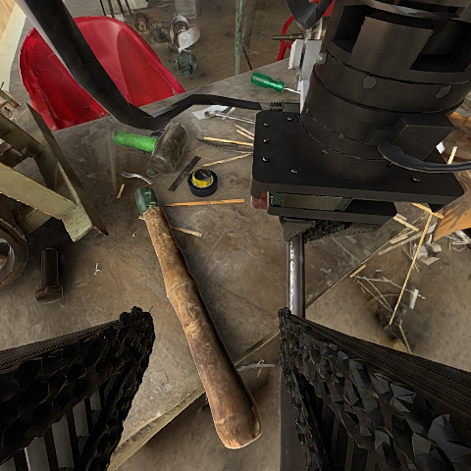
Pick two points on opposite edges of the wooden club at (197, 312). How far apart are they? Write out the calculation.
Physical size ≈ 34.3 cm
Edges: (152, 188), (246, 444)
Size in the image = sqrt((246 - 152)^2 + (444 - 188)^2) = 273 px
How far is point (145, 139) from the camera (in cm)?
38.6
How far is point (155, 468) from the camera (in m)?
0.359
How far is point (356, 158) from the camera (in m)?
0.086
